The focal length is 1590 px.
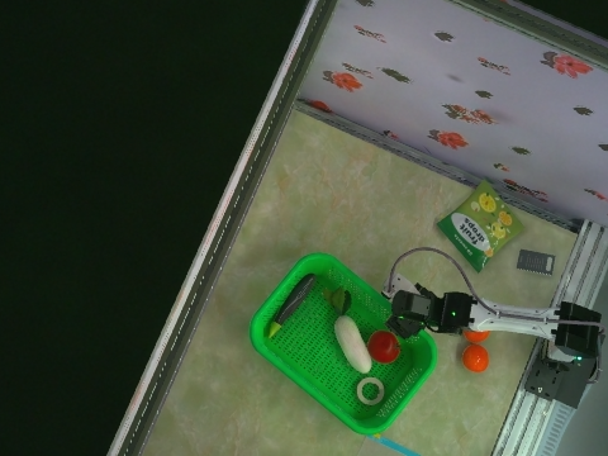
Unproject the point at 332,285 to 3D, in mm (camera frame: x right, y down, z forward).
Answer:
(63, 128, 3528)

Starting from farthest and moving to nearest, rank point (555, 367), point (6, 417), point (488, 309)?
1. point (6, 417)
2. point (555, 367)
3. point (488, 309)

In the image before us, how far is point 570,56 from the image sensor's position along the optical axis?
104.72 inches

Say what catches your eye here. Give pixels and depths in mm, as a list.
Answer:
- green plastic basket [424, 345]: 3454 mm
- red round fruit [388, 352]: 3450 mm
- green snack bag [492, 219]: 3581 mm
- dark long vegetable [297, 297]: 3484 mm
- thin dark grey slab [537, 259]: 3595 mm

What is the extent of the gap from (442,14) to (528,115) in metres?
0.407

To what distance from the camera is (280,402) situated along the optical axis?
347.7 cm

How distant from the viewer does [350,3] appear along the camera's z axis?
2946mm

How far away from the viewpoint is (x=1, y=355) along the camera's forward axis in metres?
4.196

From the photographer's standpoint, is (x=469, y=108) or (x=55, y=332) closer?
(x=469, y=108)

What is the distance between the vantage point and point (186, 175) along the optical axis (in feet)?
14.234

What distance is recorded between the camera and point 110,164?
4320 millimetres

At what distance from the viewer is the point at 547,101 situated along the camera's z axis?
3.022 m

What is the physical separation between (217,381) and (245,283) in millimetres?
227

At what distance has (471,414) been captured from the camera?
3521mm

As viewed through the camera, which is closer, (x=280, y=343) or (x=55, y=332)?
(x=280, y=343)

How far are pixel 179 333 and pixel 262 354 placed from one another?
3.003 feet

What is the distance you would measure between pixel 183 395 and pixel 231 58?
4.169ft

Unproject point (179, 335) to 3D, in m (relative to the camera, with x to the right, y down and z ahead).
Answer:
(-0.196, 0.168, 2.486)
